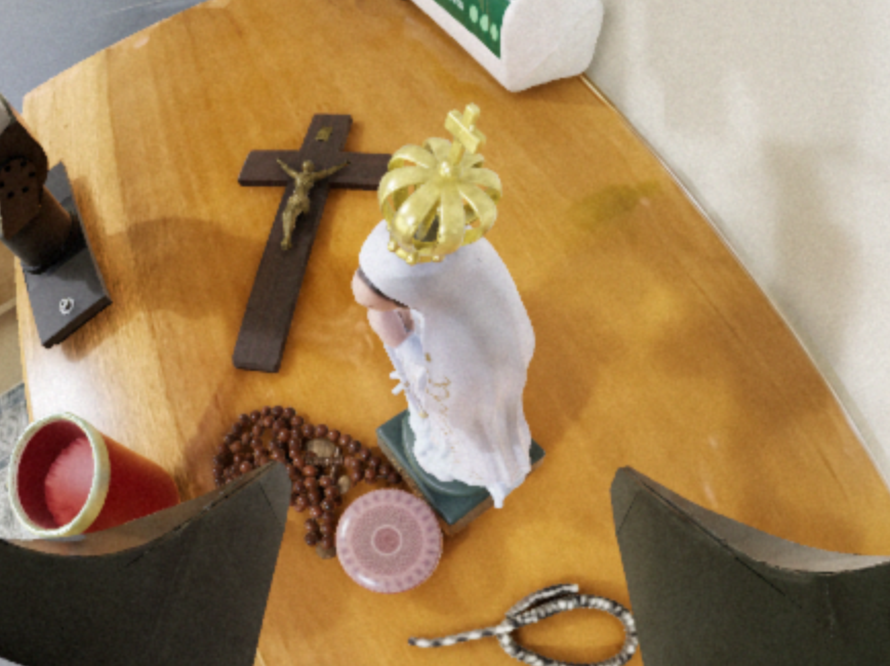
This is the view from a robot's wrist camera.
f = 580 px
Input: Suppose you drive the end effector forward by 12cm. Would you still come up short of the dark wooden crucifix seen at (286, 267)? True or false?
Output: true
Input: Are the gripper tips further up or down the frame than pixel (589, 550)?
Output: up
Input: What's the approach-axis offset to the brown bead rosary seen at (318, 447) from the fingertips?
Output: approximately 14.6cm
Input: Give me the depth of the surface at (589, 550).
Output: approximately 36.5cm
